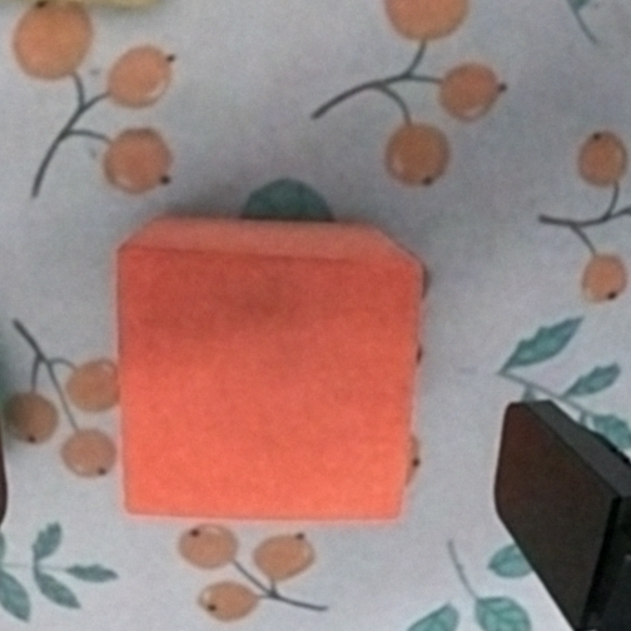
Query: Measure the width of the orange cube block from the image. (Unit: mm)
Result: ~70 mm
Query: Estimate the distance from the camera to the orange cube block. (Unit: mm)
Result: ~158 mm
